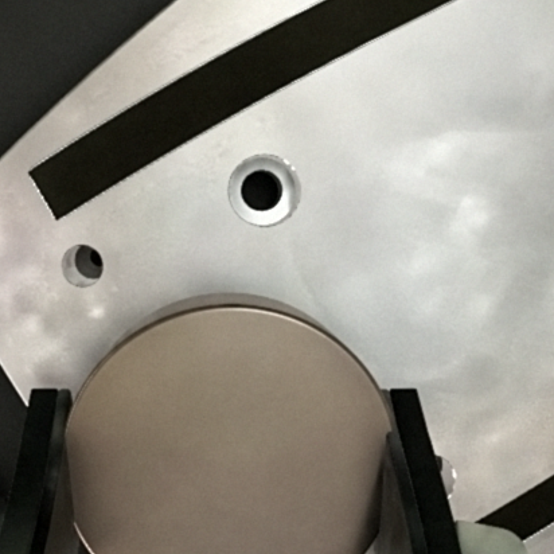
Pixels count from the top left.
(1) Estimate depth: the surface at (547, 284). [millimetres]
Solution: 138 millimetres from the camera.
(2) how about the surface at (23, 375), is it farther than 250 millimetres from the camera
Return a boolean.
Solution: false
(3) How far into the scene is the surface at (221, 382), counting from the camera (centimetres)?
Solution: It's roughly 10.3 centimetres from the lens.
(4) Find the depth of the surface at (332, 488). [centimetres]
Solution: Approximately 10.6 centimetres.
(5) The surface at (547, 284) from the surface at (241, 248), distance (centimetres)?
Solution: 6.4 centimetres or so.
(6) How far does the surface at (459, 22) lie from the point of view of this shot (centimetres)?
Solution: Its depth is about 13.0 centimetres.
